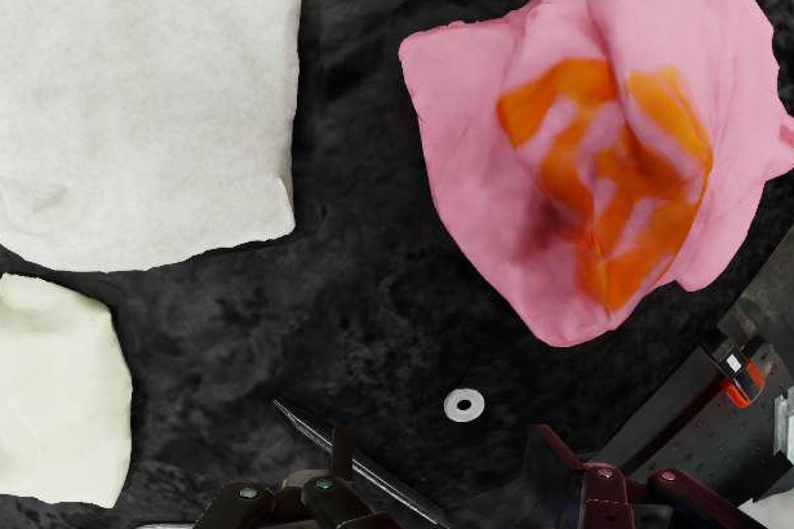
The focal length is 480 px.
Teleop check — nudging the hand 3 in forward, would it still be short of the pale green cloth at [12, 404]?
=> No
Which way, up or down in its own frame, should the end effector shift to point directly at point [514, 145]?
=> up
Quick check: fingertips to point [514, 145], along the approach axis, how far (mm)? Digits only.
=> 8
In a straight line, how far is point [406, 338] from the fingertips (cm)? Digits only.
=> 7.3
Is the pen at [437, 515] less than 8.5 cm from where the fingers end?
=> No
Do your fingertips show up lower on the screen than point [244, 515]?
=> No
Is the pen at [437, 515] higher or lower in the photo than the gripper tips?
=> Lower
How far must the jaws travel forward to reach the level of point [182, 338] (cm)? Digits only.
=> 7.2
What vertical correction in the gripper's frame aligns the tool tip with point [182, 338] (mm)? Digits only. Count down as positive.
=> -22
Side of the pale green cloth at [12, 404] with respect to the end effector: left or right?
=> left
